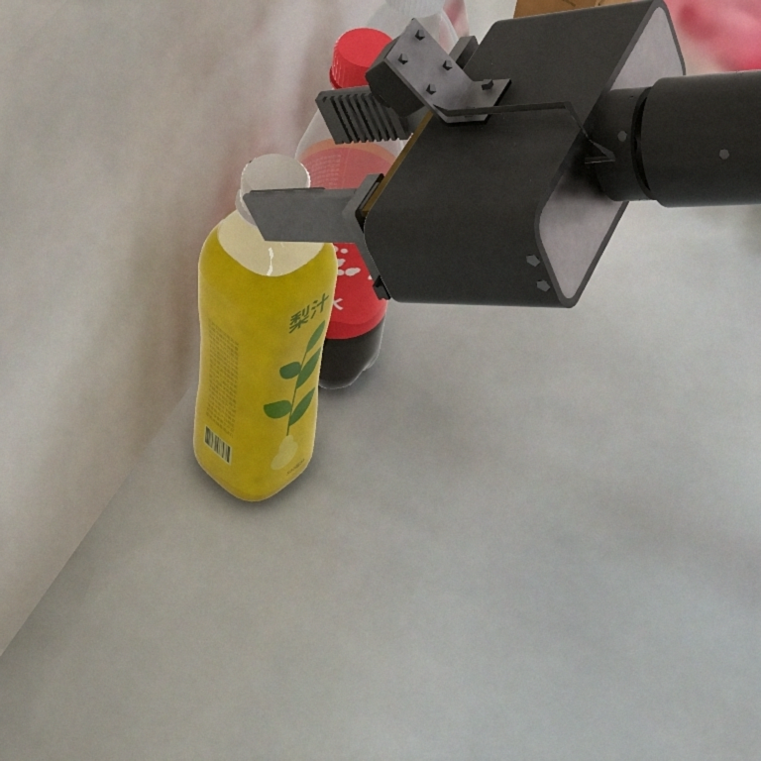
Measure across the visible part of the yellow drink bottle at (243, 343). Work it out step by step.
Actual span: about 5.9 cm
Edges: (201, 338), (321, 355)
Apparent span = sqrt((321 - 201)^2 + (355 - 338)^2) = 121 px
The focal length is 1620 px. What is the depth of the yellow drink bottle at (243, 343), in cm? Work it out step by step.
Distance = focal length * actual span / apparent span = 1620 * 5.9 / 121 = 79.0 cm
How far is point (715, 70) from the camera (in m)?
1.025
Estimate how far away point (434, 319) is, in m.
0.947
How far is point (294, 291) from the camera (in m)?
0.727
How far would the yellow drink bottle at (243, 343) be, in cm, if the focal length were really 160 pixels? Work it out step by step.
Distance = focal length * actual span / apparent span = 160 * 5.9 / 121 = 7.8 cm
